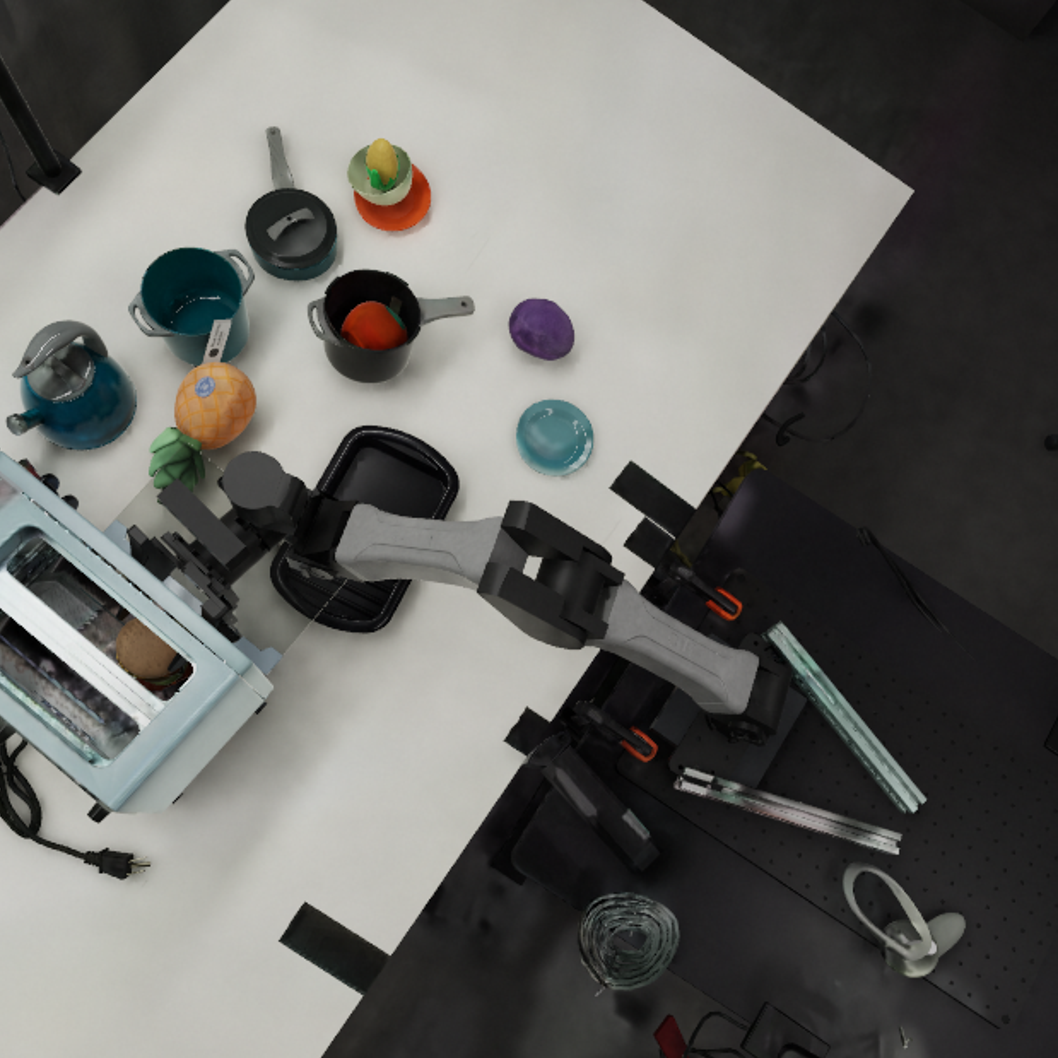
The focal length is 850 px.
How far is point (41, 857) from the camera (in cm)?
92.6
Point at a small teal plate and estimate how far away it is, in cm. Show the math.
Position in the image: (549, 450)
Opposite edges: (516, 438), (593, 438)
Size in the image = 593 - 516 = 77 px
Physical size ~ 9.9 cm
Distance = focal length * physical size / size in the image = 850 * 9.9 / 77 = 109.3 cm
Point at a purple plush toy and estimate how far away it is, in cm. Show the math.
Position in the image: (546, 329)
Opposite edges: (511, 312), (573, 344)
Size in the image = sqrt((573 - 511)**2 + (344 - 312)**2) = 70 px
Physical size ~ 8.8 cm
Distance = focal length * physical size / size in the image = 850 * 8.8 / 70 = 106.9 cm
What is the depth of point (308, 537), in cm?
85.6
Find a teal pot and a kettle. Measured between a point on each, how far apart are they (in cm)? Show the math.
Teal pot: at (197, 301), depth ~ 106.5 cm
Kettle: at (76, 431), depth ~ 97.8 cm
Gap across the image ~ 21.6 cm
Depth gap = 106.5 - 97.8 = 8.7 cm
Straight-line distance = sqrt(gap across the image**2 + depth gap**2) = sqrt(21.6**2 + 8.7**2) = 23.3 cm
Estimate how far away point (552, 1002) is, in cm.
169.2
